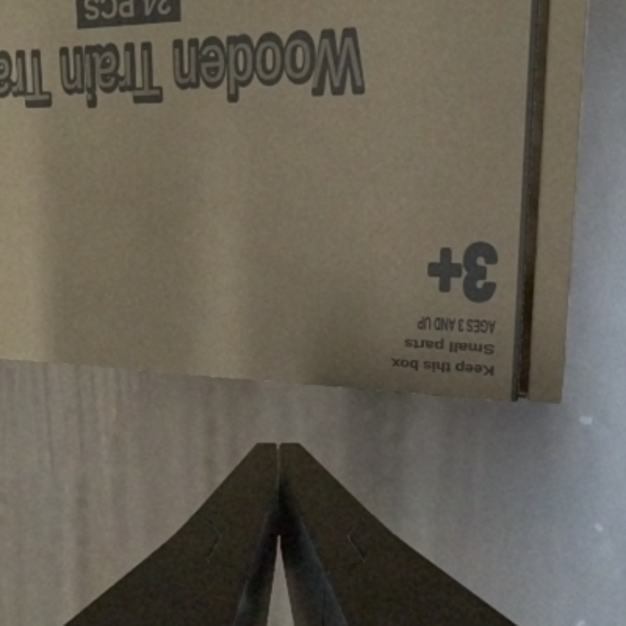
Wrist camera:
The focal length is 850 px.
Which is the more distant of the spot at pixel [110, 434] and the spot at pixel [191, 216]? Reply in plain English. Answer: Of the pair the spot at pixel [110, 434] and the spot at pixel [191, 216], the one farther out is the spot at pixel [110, 434].
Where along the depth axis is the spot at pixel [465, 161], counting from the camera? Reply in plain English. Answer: The depth of the spot at pixel [465, 161] is 193 mm.
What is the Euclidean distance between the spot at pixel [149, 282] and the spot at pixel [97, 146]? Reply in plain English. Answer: Going straight from the spot at pixel [149, 282] to the spot at pixel [97, 146] covers 38 mm.
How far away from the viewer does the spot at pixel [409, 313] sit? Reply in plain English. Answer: The spot at pixel [409, 313] is at a depth of 202 mm.
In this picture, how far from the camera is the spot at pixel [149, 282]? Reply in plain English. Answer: The camera is separated from the spot at pixel [149, 282] by 221 mm.
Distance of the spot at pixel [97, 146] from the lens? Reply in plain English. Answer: The spot at pixel [97, 146] lies at roughly 219 mm from the camera.
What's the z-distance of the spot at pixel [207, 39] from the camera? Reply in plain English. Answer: The spot at pixel [207, 39] appears at a camera distance of 206 mm.
